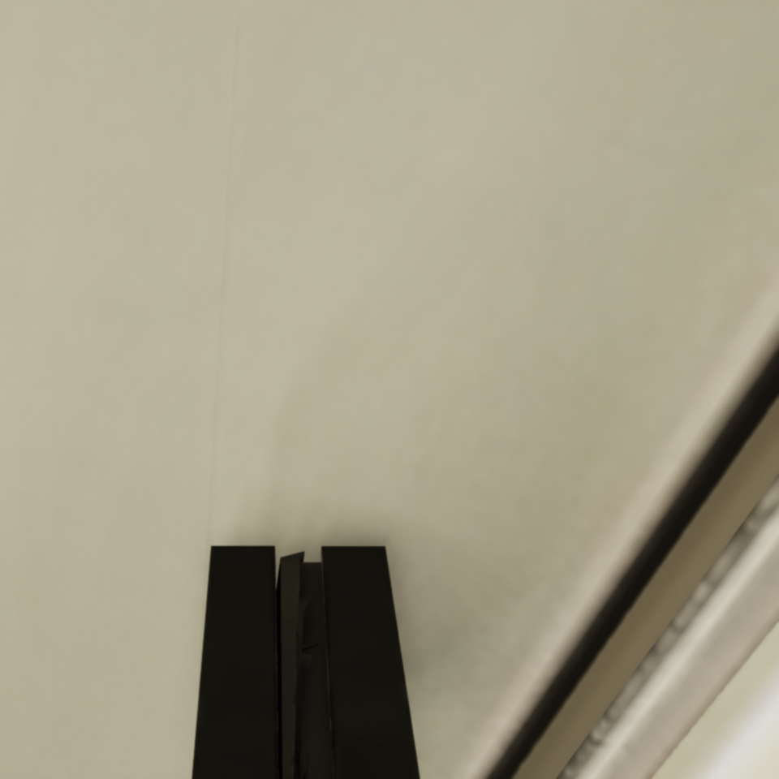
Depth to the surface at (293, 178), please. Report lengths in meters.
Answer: 0.109
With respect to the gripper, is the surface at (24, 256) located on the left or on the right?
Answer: left
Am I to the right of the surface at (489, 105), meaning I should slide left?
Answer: Nope.
